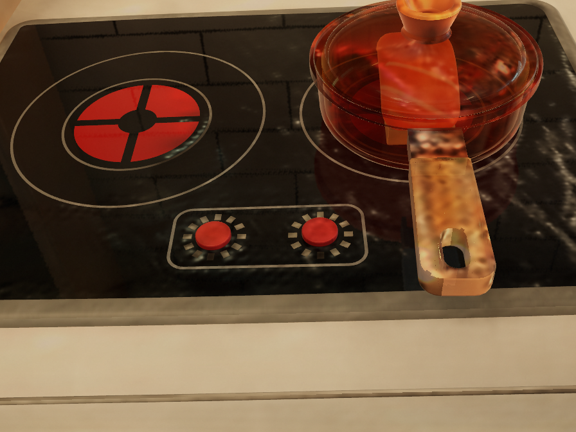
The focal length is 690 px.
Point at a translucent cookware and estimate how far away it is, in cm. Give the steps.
Pixel: (435, 62)
Edge pixels: (313, 53), (536, 53)
Apparent span = 536 - 313 = 223 px
True span: about 8.3 cm
Distance = focal length * true span / apparent span = 690 * 8.3 / 223 = 25.7 cm
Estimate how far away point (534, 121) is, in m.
0.279
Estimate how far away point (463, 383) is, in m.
0.199
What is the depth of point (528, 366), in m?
0.203
